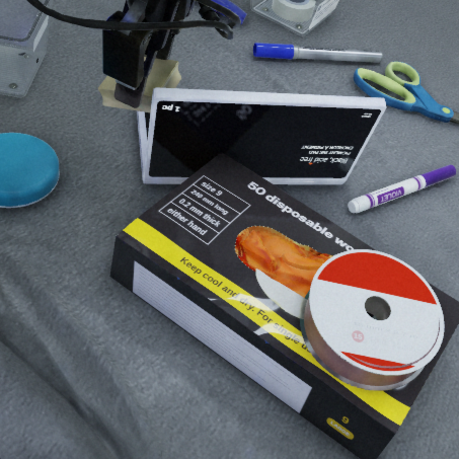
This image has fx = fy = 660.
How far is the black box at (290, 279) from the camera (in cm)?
52.7
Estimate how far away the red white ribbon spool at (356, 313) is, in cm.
44.6
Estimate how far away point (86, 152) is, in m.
0.621
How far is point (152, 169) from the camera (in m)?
0.577
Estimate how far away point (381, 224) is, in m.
0.637
